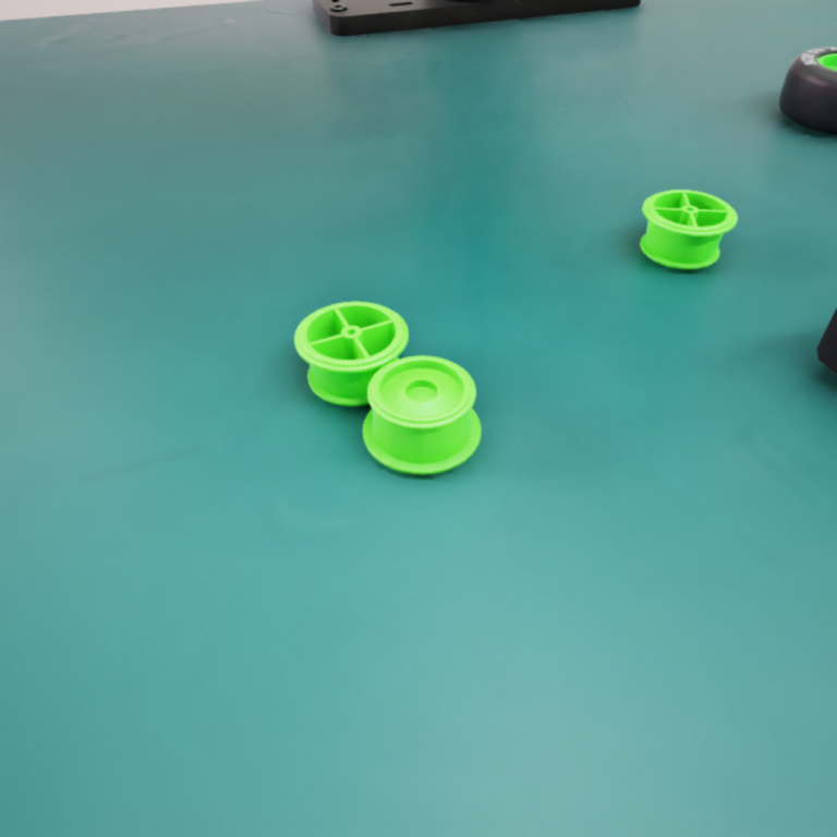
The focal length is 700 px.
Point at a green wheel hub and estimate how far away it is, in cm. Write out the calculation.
Position in the image: (410, 439)
Edge pixels: (421, 355), (421, 474)
Apparent size = 474 - 355 = 119 px
Physical size ≈ 2.9 cm
Depth = focal length · physical size / apparent size = 700 · 2.9 / 119 = 17.1 cm
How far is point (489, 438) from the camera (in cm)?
17.0
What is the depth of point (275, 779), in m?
0.11
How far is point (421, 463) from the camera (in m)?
0.16
